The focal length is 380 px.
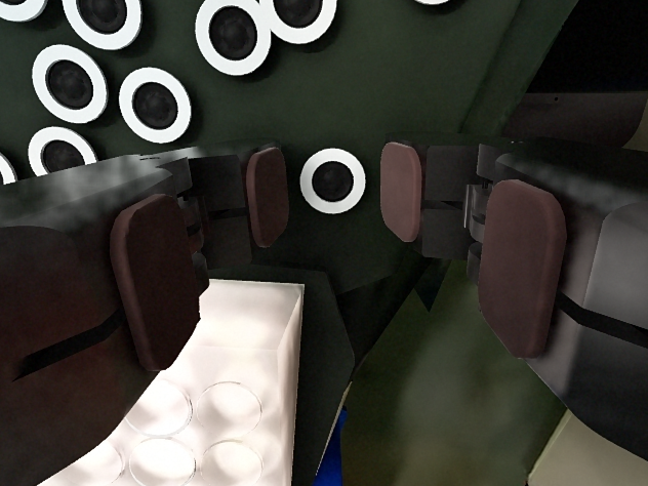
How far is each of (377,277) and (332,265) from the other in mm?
22

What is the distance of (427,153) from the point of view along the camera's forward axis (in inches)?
4.11

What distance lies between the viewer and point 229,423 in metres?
0.154

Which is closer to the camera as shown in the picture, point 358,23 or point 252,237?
point 252,237

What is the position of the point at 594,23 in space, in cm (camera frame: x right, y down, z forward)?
(27.7, -22.5, 38.9)

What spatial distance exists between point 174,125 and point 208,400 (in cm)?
10.9

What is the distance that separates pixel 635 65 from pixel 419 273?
31.9cm

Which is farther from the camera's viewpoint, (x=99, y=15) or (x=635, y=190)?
(x=99, y=15)

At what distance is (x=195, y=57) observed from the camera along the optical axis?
14.6 cm

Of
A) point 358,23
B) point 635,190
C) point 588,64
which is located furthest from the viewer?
point 588,64

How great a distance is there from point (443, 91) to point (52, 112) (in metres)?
0.151

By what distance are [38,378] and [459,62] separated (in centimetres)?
15.7

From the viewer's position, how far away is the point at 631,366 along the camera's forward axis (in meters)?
0.049

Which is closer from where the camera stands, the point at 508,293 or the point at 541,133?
the point at 508,293

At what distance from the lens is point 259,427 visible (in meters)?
0.157

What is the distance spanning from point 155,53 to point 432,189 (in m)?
0.116

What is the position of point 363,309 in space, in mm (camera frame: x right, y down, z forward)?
(21, 35, 198)

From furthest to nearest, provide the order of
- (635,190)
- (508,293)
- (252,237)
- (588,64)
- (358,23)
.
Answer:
(588,64) > (358,23) > (252,237) > (508,293) > (635,190)

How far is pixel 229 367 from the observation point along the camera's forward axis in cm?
14.9

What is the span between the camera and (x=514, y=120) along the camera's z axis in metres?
0.728

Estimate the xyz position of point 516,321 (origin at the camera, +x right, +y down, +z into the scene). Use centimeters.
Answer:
(3.3, 1.4, 6.5)

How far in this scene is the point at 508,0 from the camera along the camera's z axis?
0.453 ft

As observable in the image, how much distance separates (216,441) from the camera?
157 millimetres
